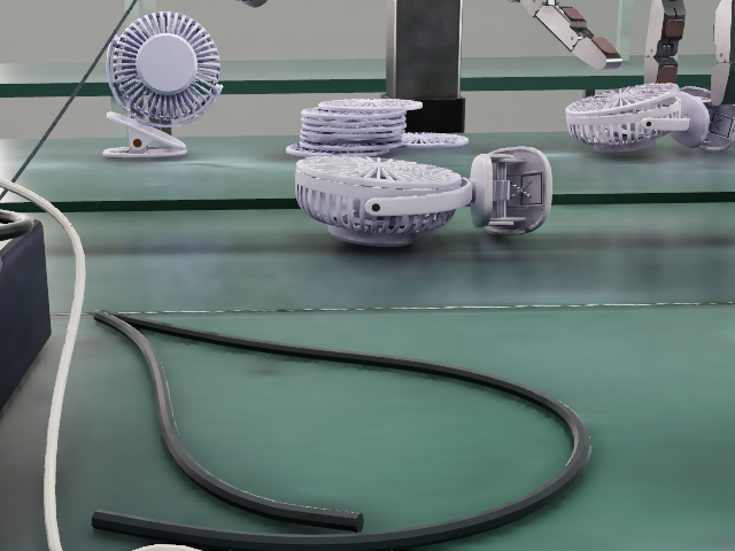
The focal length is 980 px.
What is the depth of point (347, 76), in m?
3.020
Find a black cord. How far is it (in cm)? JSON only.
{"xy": [349, 357], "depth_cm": 54.0}
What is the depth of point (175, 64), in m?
1.247
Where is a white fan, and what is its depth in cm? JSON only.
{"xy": [508, 177], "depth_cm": 84.6}
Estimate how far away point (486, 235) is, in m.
0.865
